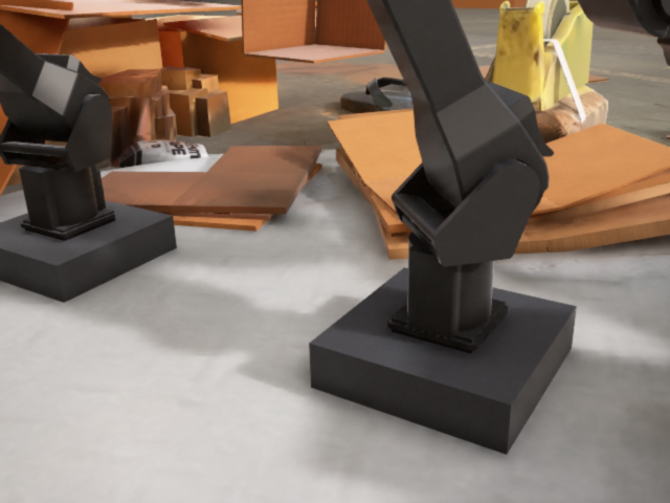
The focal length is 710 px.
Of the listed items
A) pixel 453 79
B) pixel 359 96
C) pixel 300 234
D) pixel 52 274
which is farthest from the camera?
pixel 359 96

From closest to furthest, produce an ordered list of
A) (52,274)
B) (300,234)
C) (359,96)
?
(52,274) → (300,234) → (359,96)

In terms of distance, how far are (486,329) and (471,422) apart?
2.75 inches

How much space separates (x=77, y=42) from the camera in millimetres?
1060

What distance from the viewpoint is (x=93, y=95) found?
647mm

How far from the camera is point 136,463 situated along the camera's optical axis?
16.72 inches

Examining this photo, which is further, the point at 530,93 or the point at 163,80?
the point at 163,80

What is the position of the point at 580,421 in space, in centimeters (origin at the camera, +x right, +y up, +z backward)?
(15.6, -10.8, -45.2)

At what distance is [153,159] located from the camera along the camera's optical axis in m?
1.03

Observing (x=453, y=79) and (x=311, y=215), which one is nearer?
(x=453, y=79)

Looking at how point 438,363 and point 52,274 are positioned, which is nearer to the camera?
point 438,363

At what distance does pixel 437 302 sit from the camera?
0.46 meters

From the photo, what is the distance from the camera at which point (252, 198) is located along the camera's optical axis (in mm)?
806

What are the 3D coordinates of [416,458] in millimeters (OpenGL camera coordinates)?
(48, -123, -423)

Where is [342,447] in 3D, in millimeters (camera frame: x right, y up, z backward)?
(5, -120, -434)

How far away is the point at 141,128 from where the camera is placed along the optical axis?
107.2cm

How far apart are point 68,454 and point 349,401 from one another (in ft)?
0.59

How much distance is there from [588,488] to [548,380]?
96mm

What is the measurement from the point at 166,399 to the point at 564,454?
259 mm

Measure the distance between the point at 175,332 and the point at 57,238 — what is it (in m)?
0.18

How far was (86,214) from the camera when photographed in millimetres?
675

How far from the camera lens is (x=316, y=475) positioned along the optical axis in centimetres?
41.2

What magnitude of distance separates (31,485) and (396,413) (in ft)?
0.73
